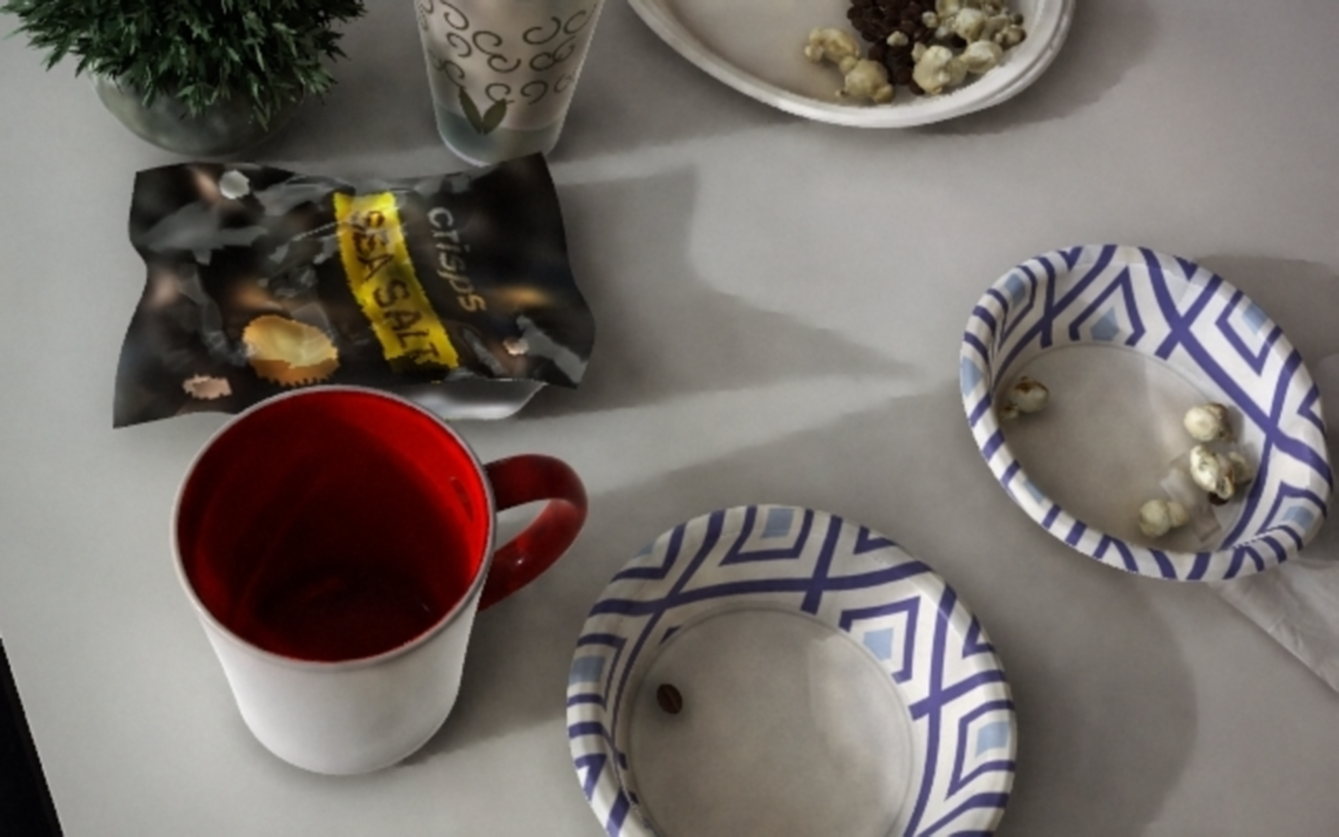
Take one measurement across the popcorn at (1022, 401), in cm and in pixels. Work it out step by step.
Real size ~ 2.1 cm
Endpoints: (1004, 420), (1041, 383)
Size in the image = sqrt((1041 - 1004)**2 + (420 - 383)**2) = 52 px
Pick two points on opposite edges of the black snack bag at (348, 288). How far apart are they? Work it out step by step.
Real size ~ 15.8 cm
Endpoints: (142, 294), (575, 283)
Size in the image = sqrt((575 - 142)**2 + (294 - 283)**2) = 433 px
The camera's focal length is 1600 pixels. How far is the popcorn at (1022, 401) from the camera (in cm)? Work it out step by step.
Depth = focal length * real size / size in the image = 1600 * 2.1 / 52 = 64.6 cm
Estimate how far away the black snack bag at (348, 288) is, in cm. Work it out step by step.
Depth = focal length * real size / size in the image = 1600 * 15.8 / 433 = 58.4 cm
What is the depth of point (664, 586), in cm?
54.8
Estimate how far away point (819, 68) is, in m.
0.725
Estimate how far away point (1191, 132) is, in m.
0.741
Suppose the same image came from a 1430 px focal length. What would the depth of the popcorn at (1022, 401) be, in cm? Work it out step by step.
Depth = focal length * real size / size in the image = 1430 * 2.1 / 52 = 57.8 cm
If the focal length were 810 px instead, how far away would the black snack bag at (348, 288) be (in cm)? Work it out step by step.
Depth = focal length * real size / size in the image = 810 * 15.8 / 433 = 29.6 cm
